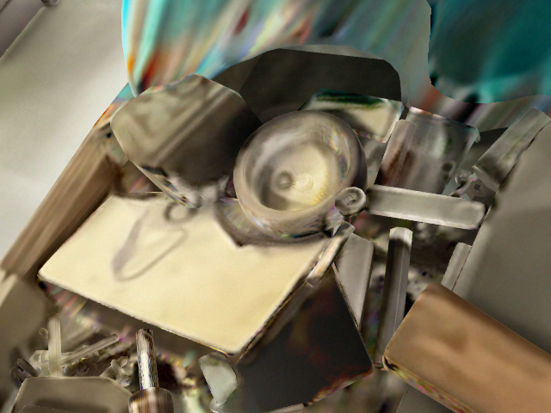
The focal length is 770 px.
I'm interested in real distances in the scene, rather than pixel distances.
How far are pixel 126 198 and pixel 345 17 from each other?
11.9 cm

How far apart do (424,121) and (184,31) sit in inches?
3.60

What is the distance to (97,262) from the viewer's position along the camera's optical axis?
301 millimetres

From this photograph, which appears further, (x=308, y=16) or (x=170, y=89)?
(x=170, y=89)

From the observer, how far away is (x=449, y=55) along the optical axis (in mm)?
261

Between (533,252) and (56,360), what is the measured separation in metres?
0.185

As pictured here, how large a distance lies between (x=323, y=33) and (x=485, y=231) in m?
0.102

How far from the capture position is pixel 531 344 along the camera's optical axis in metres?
0.191

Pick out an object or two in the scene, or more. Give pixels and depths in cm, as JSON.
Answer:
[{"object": "flat grey bar", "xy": [449, 205], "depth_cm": 24.0}, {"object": "cream rectangular board", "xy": [240, 266], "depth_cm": 27.8}, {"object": "brownish stepped cylinder", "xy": [161, 397], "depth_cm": 25.7}, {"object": "round shallow metallic cup", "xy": [275, 189], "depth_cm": 29.4}]

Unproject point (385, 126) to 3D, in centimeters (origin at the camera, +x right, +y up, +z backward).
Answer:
(4.1, 3.0, -29.2)

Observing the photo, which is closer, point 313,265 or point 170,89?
point 313,265

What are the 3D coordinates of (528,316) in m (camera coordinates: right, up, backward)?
(0.068, -0.030, -0.208)

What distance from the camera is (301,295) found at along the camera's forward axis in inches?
10.45

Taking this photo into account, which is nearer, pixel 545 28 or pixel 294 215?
pixel 545 28

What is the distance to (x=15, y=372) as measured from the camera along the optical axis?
1.031ft

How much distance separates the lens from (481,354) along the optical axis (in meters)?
0.189

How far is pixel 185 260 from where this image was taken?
290 millimetres

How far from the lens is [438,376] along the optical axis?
189 mm
